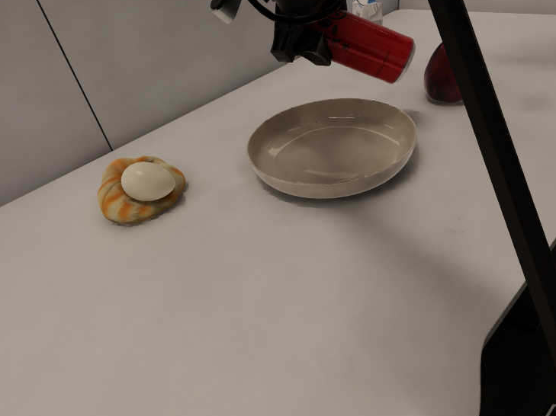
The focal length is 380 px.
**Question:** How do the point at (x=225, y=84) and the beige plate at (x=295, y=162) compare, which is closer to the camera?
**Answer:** It's the beige plate at (x=295, y=162).

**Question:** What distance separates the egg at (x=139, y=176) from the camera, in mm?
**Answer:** 426 millimeters, roughly.

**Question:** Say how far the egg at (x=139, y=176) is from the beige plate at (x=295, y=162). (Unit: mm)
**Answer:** Estimated: 193 millimeters.

